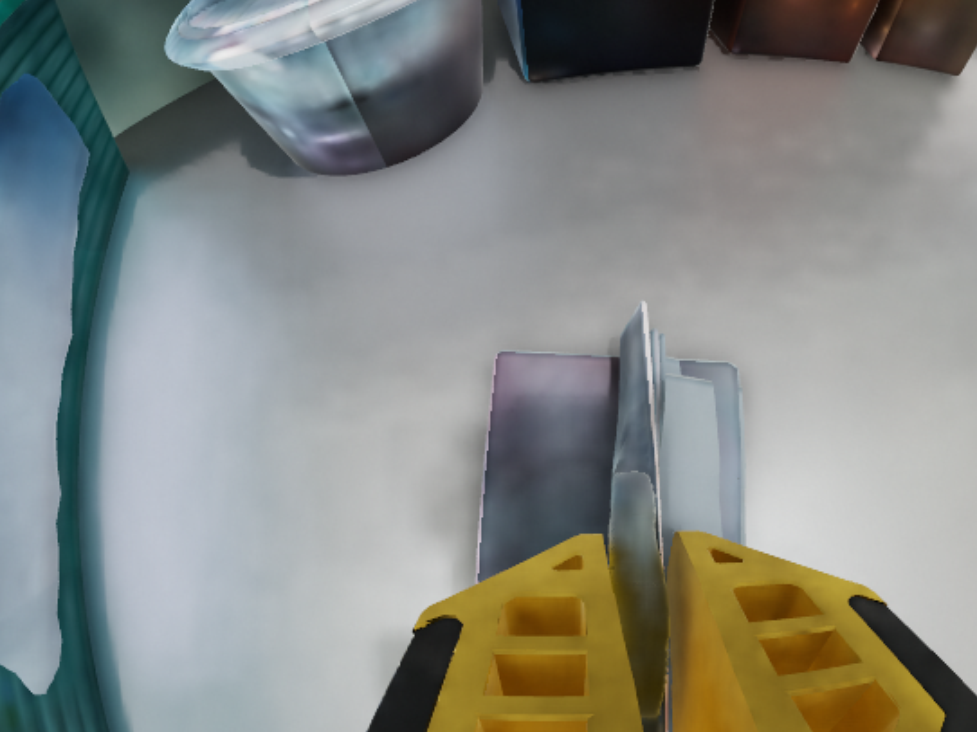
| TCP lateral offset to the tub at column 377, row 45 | 0.076 m to the left. |
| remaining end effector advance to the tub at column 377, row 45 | 0.119 m. |
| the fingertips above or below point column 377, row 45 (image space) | Below. |
